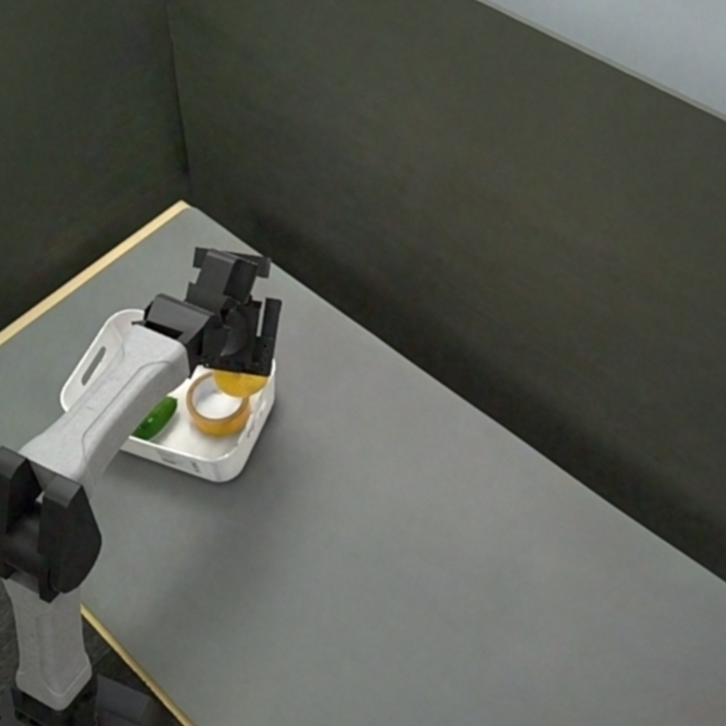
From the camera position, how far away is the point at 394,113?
127.5cm

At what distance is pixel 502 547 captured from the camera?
115.8 centimetres

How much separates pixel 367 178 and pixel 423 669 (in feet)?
2.64

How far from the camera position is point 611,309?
4.016 ft

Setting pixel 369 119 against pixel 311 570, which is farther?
pixel 369 119

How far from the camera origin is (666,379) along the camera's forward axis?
1.24 meters

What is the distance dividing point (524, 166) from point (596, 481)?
2.189 feet

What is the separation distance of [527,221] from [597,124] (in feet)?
0.73

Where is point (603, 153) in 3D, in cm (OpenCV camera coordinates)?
(30.4, -26.6, 105.0)

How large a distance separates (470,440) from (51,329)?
704 mm

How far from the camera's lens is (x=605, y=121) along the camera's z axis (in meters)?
1.02

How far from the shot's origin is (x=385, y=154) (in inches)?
53.40

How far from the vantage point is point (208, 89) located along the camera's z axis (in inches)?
63.44

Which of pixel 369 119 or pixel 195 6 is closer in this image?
pixel 369 119

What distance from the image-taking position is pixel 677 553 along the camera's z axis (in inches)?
45.59

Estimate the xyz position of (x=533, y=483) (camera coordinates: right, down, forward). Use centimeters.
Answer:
(24.7, 17.5, 121.2)

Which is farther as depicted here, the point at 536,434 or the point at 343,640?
the point at 536,434
